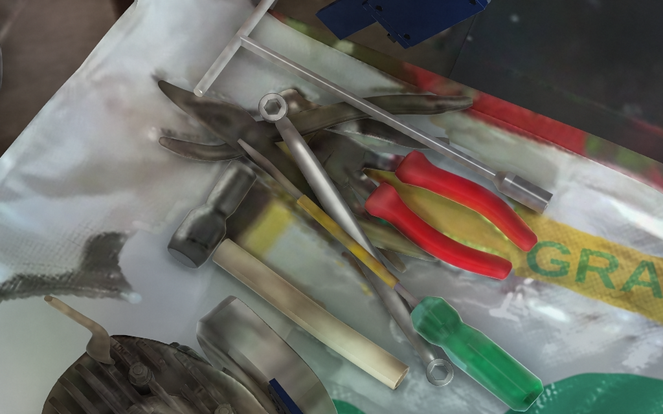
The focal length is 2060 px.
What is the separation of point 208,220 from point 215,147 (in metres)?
0.07

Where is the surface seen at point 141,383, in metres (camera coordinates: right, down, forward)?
(-0.119, 0.110, 1.287)

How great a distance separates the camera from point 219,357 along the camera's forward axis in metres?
1.36

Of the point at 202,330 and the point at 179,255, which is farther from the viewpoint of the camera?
the point at 179,255

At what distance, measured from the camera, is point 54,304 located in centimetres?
120.2

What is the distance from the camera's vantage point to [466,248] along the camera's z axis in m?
1.47

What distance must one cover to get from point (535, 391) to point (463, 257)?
0.367ft

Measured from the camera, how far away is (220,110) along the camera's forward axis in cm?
151.4

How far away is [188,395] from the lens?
1.29 m

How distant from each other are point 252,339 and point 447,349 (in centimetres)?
16.6

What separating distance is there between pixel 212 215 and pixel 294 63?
5.25 inches

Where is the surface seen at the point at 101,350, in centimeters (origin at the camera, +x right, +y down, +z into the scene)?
(-14.2, 8.9, 126.9)

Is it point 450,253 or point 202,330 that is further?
point 450,253

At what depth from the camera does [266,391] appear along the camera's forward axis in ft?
4.37

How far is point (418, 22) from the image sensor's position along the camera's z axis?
133.8 cm

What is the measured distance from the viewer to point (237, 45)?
1516 mm
